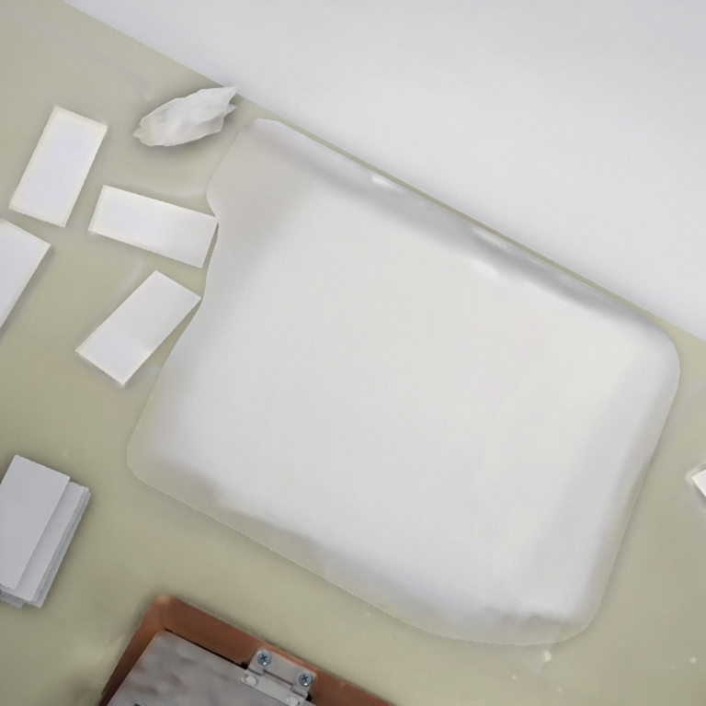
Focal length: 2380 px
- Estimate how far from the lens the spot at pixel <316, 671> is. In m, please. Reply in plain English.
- Around 1.32 m.
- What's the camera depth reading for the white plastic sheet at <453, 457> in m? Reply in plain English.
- The white plastic sheet at <453, 457> sits about 1.39 m away.
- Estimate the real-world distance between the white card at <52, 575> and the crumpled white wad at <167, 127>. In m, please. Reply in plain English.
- Around 0.30 m, point to point.
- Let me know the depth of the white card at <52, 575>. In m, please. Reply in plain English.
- Close to 1.33 m.
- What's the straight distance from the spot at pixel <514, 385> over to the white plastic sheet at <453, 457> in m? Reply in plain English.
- I get 0.06 m.
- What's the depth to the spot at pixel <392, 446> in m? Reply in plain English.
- The spot at pixel <392, 446> sits about 1.39 m away.
